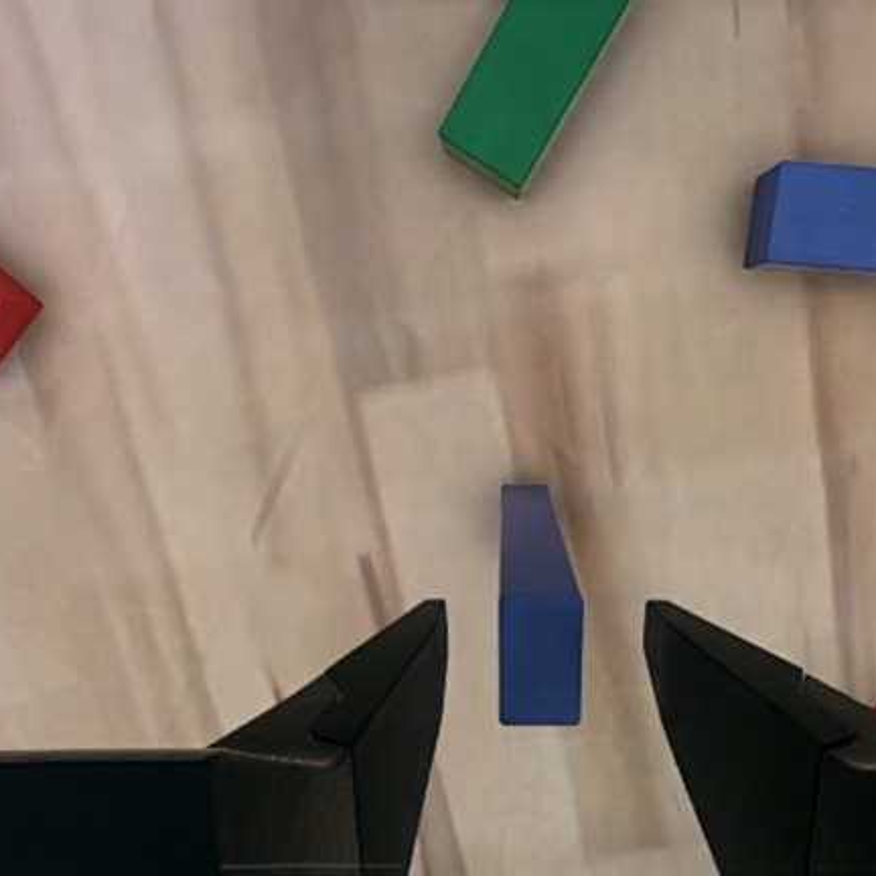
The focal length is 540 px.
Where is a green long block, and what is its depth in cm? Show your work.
Location: (546, 84)
Opposite edges: (483, 46), (577, 101)
Size in pixels = sqrt((577 - 483)^2 + (101 - 46)^2) = 109 px
Actual size ≈ 2.7 cm
Depth = focal length * actual size / size in pixels = 540 * 2.7 / 109 = 13.4 cm
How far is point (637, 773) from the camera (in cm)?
18.6
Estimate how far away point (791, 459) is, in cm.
16.5
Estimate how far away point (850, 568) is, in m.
0.172
